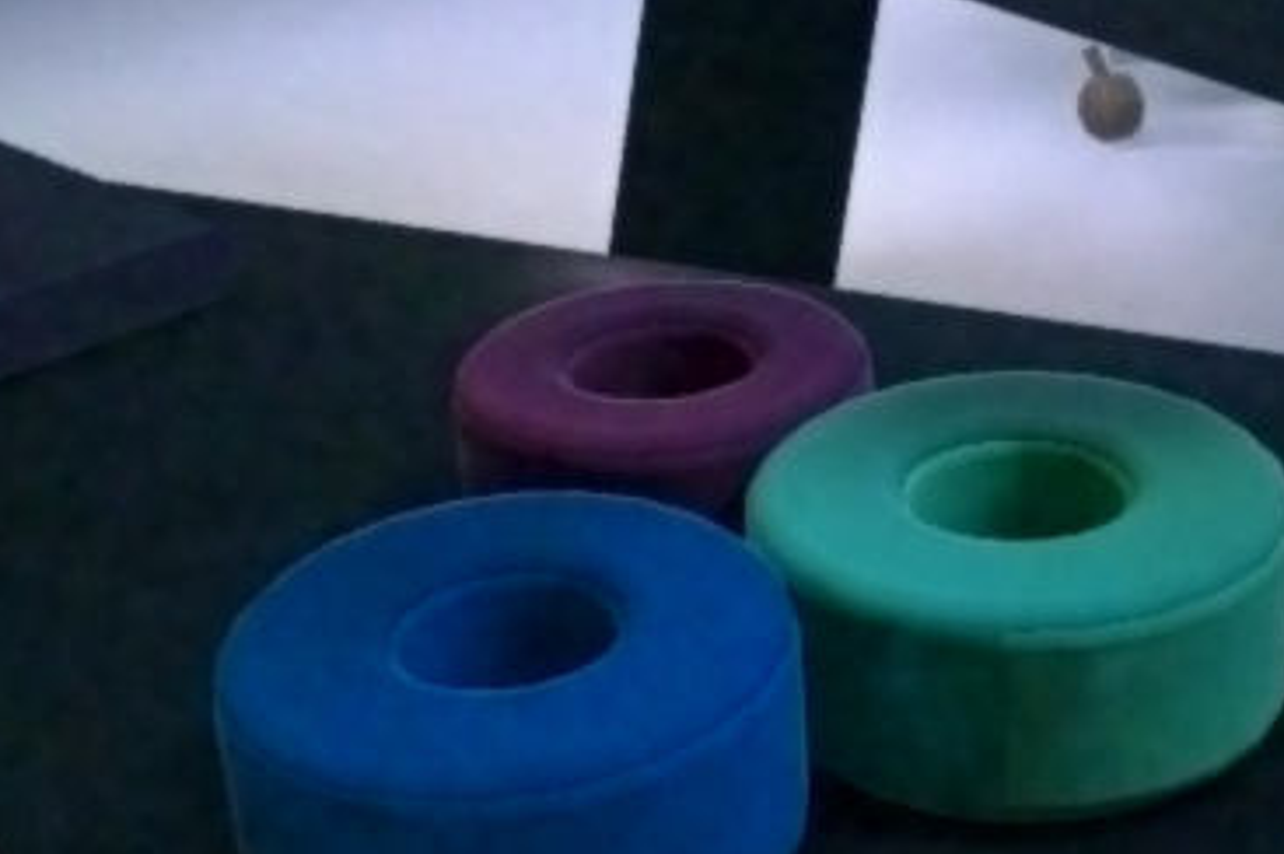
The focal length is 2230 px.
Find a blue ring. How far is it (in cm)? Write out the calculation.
Position in the image: (414, 831)
Endpoints: (228, 797), (804, 701)
Apparent span = sqrt((804 - 228)**2 + (797 - 701)**2) = 584 px
True span ~ 3.4 cm
Distance from the camera = focal length * true span / apparent span = 2230 * 3.4 / 584 = 13.0 cm
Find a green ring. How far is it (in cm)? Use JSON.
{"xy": [1065, 656], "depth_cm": 13.5}
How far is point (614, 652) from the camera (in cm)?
13.3
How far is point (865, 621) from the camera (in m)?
0.138
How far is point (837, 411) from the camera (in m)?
0.162
